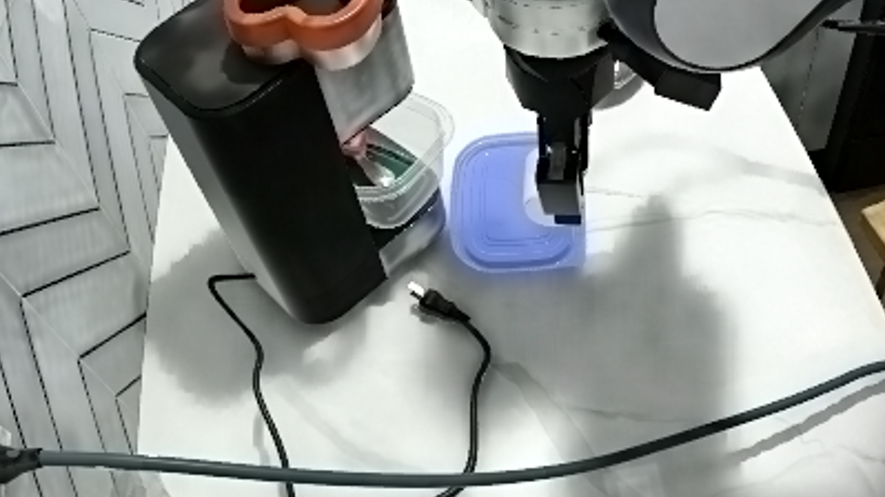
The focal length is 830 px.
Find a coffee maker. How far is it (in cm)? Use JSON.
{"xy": [309, 194], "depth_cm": 57.5}
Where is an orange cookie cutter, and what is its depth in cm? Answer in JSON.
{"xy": [311, 43], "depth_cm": 47.4}
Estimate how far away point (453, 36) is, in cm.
89.4
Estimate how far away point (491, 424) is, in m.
0.623
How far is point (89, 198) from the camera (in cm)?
64.4
